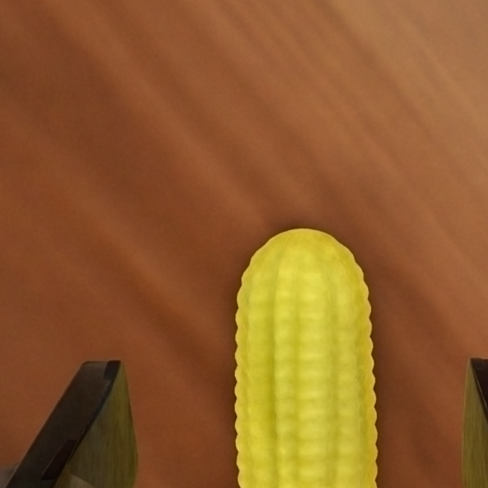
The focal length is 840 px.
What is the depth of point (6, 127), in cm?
21.1
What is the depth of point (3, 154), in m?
0.211
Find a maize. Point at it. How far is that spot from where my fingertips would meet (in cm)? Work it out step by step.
Where the fingertips would meet: pixel (299, 402), depth ≈ 13.8 cm
Maize: pixel (328, 359), depth ≈ 18.2 cm
Forward = object depth - fingertip depth = 18.2 - 13.8 = 4.4 cm
Right of the fingertips ≈ 0.4 cm
Down from the fingertips ≈ -0.2 cm
Straight-line distance = √(forward² + right² + down²) = √(4.4² + 0.4² + (-0.2)²) = 4.4 cm
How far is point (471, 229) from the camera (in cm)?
20.9
